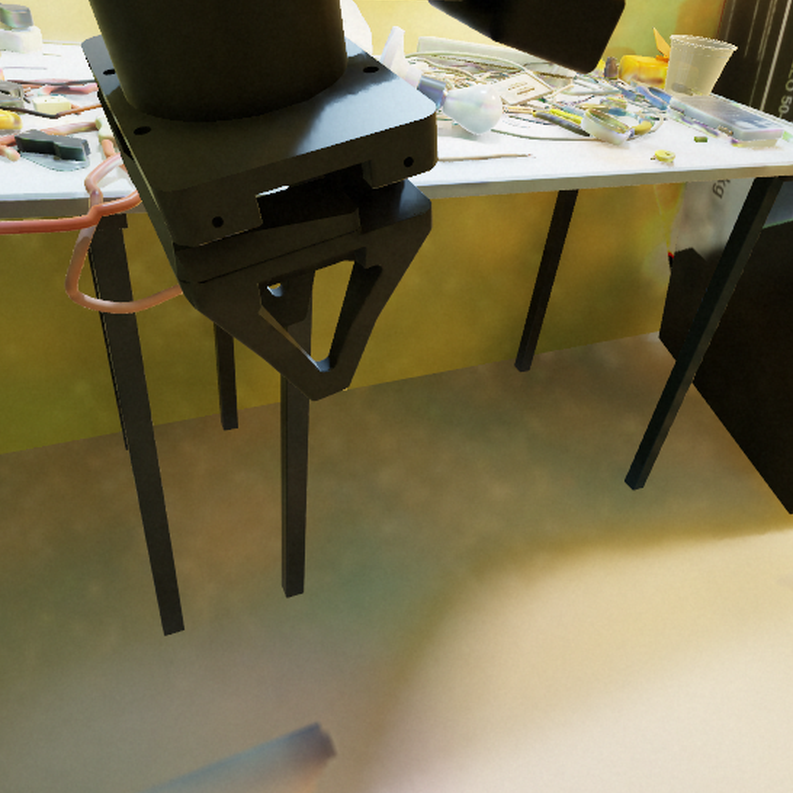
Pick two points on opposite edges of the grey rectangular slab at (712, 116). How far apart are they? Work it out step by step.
True size ≈ 17.1 cm
Edges: (671, 99), (775, 143)
Apparent size = √((775 - 671)² + (143 - 99)²) = 113 px
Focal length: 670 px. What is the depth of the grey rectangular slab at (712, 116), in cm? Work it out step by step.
Depth = focal length · true size / apparent size = 670 · 17.1 / 113 = 101.4 cm
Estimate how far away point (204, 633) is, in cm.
107.7
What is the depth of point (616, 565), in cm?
129.2
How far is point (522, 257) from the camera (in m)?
1.62
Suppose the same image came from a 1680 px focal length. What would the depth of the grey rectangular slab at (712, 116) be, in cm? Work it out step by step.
Depth = focal length · true size / apparent size = 1680 · 17.1 / 113 = 254.2 cm
